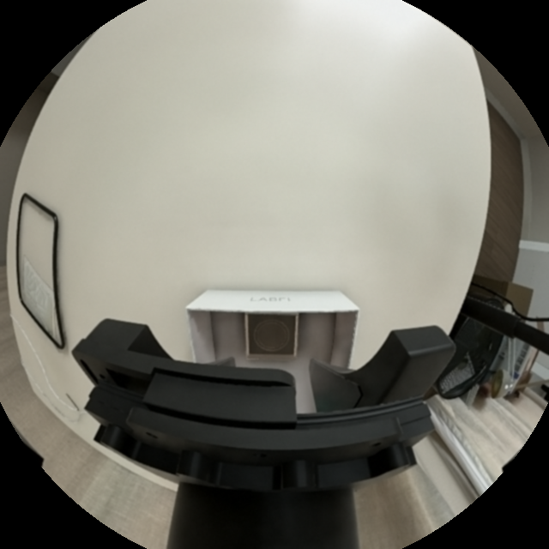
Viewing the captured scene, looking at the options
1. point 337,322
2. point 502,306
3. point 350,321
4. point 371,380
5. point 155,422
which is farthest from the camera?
point 502,306

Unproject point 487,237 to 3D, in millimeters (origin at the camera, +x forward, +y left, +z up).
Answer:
(865, -1445, 253)

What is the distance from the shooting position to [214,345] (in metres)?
0.180

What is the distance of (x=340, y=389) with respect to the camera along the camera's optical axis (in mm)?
79

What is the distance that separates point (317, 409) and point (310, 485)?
0.107m

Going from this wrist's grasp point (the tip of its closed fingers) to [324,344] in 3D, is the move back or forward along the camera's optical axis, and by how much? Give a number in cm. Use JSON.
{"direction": "forward", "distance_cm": 2.8}

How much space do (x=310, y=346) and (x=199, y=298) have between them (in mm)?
106

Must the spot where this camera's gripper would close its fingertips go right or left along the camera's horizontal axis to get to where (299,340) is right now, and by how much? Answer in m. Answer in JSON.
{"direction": "right", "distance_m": 0.024}

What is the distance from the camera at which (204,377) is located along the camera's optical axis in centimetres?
3.5

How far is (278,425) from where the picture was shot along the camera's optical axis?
0.096 ft

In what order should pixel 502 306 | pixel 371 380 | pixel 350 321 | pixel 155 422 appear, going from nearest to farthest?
pixel 155 422 < pixel 371 380 < pixel 350 321 < pixel 502 306

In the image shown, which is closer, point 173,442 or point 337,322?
point 173,442

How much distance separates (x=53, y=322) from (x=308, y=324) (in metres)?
0.377

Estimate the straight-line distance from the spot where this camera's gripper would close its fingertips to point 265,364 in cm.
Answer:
3.7

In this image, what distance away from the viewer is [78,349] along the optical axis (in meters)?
0.034

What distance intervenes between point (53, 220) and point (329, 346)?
0.365 meters

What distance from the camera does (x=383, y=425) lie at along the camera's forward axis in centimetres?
2.5

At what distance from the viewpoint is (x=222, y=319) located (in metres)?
0.176

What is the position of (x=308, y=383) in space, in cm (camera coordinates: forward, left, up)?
(18.7, -3.4, -10.9)

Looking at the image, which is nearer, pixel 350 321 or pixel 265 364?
pixel 350 321

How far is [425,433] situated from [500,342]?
125.0 cm

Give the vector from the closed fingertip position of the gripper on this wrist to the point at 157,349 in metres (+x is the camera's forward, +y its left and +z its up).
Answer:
(-0.098, 0.033, 0.046)

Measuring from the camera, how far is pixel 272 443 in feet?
0.079

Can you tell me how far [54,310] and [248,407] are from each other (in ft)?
1.178

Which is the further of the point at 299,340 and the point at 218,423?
the point at 299,340

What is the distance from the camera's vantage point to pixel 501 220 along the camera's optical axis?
838 mm

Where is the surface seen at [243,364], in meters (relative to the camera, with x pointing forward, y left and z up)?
(0.183, 0.030, -0.085)
